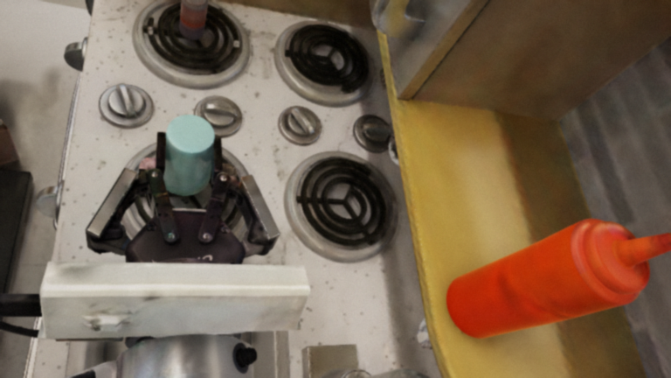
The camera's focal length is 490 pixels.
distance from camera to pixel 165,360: 0.280 m
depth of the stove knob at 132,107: 0.497 m
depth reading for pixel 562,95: 0.327 m
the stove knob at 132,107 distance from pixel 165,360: 0.304 m
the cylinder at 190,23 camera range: 0.531 m
